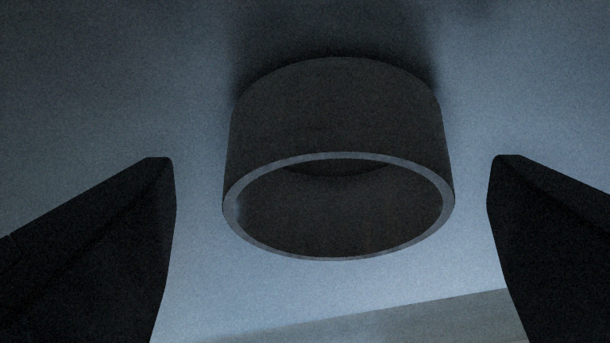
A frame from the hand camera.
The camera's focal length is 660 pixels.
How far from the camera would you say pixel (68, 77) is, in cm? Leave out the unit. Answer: 11.2
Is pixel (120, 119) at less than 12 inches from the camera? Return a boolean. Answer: true
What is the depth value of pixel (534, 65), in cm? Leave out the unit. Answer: 11.0
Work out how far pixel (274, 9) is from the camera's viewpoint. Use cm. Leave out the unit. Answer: 9.8
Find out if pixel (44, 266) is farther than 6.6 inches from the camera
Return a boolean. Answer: false
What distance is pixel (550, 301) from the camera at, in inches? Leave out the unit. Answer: 3.5
